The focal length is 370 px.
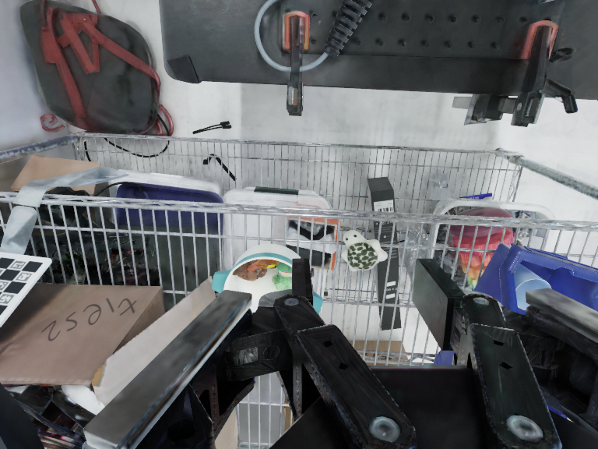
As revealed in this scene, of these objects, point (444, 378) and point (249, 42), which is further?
point (249, 42)

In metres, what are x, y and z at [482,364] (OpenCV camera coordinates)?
(0.042, 0.032, 0.085)

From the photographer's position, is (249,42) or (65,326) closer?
(249,42)

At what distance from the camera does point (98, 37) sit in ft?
3.40

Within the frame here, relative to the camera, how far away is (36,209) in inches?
22.47

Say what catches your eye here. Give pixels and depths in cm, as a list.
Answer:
- rucksack (96, 86): 107.6 cm
- translucent strip (31, 194): 55.6 cm
- black box (383, 187): 103.5 cm

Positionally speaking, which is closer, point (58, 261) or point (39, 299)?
point (39, 299)

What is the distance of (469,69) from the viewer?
1.443ft

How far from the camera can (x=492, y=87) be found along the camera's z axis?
0.45 meters

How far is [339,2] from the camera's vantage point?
16.21 inches

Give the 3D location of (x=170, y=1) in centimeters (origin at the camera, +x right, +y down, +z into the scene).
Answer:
(-14.7, -25.5, 42.9)

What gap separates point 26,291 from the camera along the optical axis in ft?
1.68

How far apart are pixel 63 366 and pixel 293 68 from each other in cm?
43.9

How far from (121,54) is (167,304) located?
2.339 ft

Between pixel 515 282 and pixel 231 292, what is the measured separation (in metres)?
0.49

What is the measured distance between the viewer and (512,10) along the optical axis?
40.6 cm

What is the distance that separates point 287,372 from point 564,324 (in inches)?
3.30

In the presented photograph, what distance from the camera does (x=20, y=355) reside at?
1.532 feet
